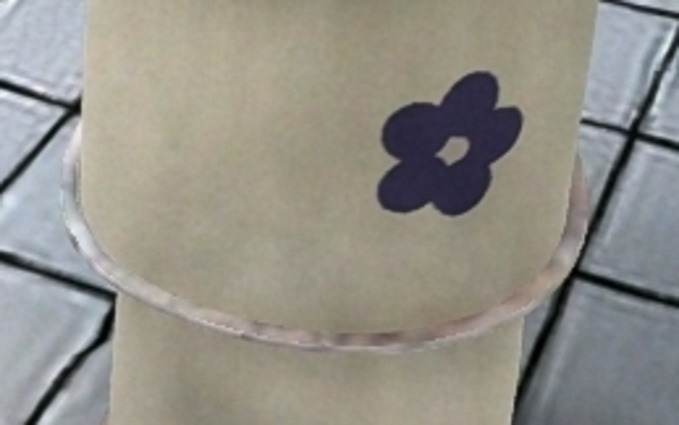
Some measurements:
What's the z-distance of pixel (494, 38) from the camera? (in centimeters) 15.8 centimeters
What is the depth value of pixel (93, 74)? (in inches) 6.9 inches
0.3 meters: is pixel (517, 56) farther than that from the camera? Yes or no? no
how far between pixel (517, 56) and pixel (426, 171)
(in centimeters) 1.6 centimeters
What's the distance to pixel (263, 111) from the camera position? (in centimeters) 15.8 centimeters
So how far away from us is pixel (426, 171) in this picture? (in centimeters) 16.4 centimeters
